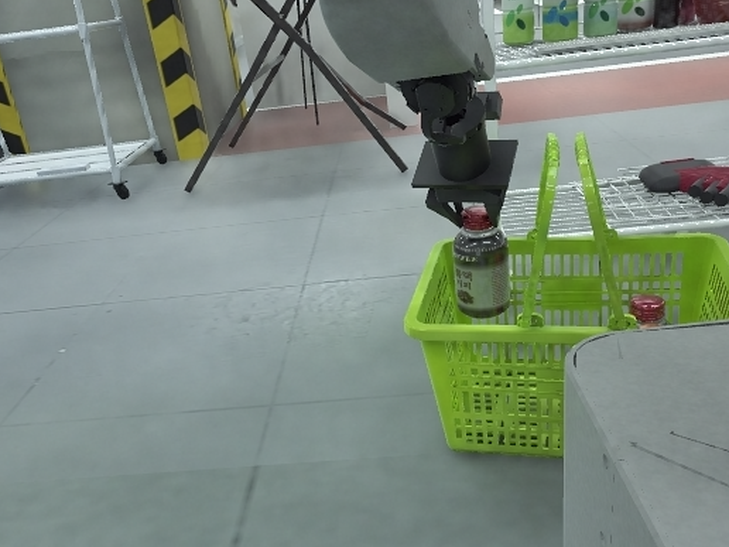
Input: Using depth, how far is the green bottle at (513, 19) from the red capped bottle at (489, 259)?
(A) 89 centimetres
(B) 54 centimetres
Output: B
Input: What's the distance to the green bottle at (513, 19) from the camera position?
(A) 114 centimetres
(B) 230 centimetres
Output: A
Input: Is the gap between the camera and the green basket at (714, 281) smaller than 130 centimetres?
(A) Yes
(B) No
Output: A
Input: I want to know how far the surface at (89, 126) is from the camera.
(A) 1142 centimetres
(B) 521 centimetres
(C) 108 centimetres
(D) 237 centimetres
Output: D
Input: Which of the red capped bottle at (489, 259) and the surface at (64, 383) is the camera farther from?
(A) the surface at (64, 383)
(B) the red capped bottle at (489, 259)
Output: A
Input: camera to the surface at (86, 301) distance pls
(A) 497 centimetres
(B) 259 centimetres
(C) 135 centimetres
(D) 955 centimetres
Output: C
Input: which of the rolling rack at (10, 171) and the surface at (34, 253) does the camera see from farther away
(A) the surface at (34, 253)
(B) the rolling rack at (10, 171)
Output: B
